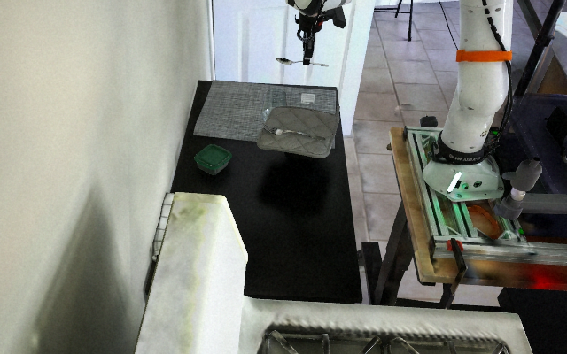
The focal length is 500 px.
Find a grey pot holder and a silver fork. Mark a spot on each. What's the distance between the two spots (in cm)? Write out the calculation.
Grey pot holder: pixel (278, 116), depth ≈ 147.1 cm
Silver fork: pixel (277, 131), depth ≈ 141.2 cm
Gap across the image ≈ 5.0 cm
Depth gap = 147.1 - 141.2 = 5.9 cm
Distance = √(gap across the image² + depth gap²) = √(5.0² + 5.9²) = 7.7 cm
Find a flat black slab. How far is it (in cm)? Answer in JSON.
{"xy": [557, 115], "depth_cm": 146.1}
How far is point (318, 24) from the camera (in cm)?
152.1
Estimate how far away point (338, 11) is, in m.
1.53
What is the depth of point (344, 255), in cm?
124.7
